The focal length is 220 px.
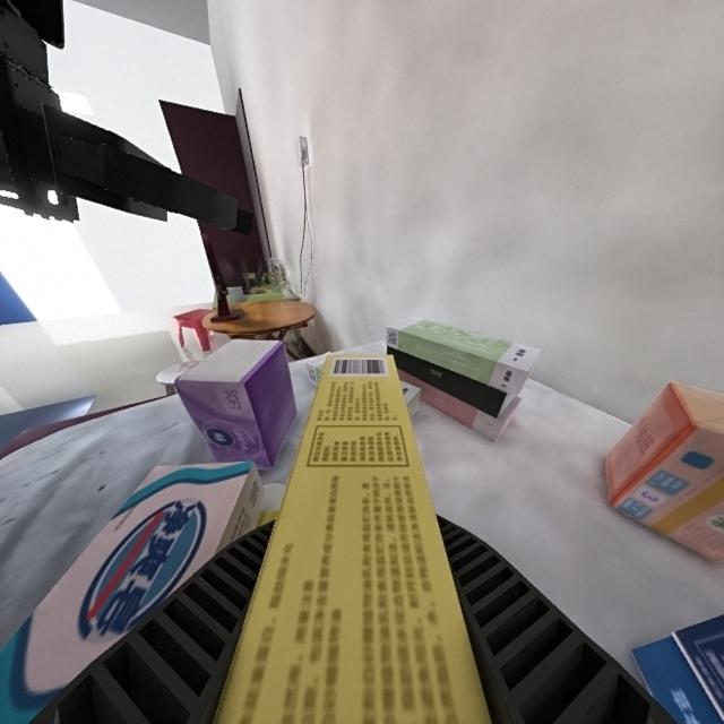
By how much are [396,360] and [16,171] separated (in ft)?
1.33

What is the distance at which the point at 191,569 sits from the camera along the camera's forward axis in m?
0.09

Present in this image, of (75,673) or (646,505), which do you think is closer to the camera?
(75,673)

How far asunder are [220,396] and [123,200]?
0.604 ft

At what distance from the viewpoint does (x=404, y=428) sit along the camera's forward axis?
8.3 centimetres

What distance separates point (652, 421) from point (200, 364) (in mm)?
419

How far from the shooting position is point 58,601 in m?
0.08

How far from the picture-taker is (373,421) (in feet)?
0.28

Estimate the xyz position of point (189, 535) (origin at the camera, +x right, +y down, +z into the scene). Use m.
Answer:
(-0.082, 0.082, 0.102)

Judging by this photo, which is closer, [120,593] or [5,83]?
[120,593]

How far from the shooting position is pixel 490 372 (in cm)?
24.7

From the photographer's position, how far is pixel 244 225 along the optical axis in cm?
27.8

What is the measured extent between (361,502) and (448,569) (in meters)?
0.02

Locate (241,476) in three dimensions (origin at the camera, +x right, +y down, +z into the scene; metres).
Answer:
(-0.071, 0.068, 0.127)

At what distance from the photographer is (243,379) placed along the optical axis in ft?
0.61

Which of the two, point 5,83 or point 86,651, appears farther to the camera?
point 5,83

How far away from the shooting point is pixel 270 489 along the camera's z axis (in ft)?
0.63
